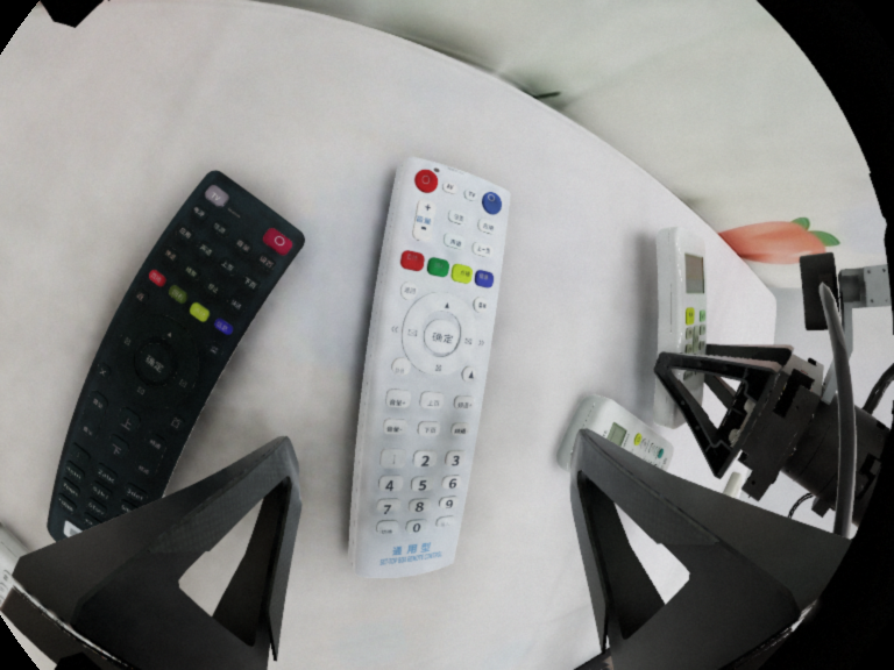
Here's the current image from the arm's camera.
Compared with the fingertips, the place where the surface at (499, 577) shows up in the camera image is lower.
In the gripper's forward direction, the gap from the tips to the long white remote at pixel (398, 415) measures 1.3 inches.
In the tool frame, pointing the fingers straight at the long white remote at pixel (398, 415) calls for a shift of 0.5 inches to the left and 0.4 inches down.
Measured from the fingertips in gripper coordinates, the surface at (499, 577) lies 1.6 inches to the right, 6.0 inches down and 1.4 inches forward.
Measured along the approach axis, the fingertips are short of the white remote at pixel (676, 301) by 3.9 inches.
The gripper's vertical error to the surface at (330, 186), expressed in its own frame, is 2.8 inches up.
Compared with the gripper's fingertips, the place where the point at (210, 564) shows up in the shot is lower.
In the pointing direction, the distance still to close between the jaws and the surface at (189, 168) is 2.0 inches.
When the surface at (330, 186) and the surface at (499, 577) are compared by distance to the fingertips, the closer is the surface at (330, 186).
